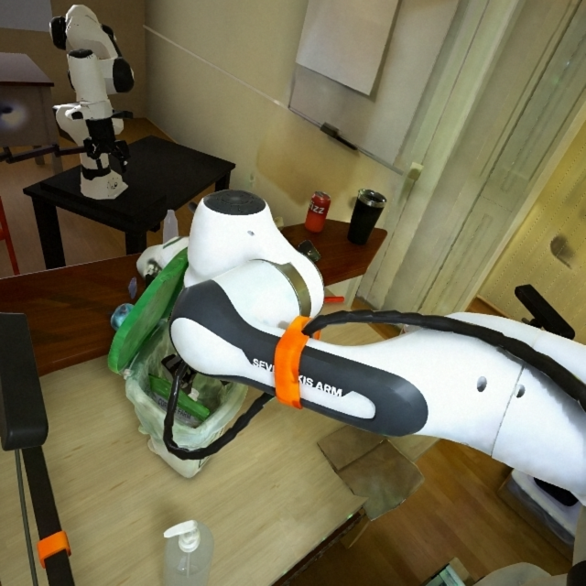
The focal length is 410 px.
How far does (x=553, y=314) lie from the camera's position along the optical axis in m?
0.899

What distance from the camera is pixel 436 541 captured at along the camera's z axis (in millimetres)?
1743

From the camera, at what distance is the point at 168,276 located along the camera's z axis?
65.4 centimetres

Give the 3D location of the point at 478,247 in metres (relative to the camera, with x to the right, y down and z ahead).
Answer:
(0.979, -0.239, 2.179)

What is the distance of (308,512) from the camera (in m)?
0.850

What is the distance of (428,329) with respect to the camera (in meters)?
0.336

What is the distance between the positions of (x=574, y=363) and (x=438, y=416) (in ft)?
0.325

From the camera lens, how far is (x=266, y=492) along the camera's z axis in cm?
86.5

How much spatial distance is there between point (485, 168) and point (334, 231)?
103.6 cm

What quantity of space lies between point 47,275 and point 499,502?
2.100 m

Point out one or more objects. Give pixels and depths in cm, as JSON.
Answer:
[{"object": "closet door", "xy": [541, 113], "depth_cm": 179.9}, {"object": "brown paper bag", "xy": [363, 474], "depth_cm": 93.1}, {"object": "travel mug", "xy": [370, 204], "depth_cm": 134.7}, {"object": "storage box", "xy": [552, 528], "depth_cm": 180.0}]

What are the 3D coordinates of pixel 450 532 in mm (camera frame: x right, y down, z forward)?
(684, 1036, 1786)

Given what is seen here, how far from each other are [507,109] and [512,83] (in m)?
0.108

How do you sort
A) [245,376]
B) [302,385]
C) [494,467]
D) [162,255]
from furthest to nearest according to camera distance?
[494,467]
[162,255]
[245,376]
[302,385]

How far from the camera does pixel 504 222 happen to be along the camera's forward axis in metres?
2.039

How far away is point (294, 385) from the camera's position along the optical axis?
340 millimetres

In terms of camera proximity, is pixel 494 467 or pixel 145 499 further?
pixel 494 467

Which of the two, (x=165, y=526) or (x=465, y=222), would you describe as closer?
(x=165, y=526)
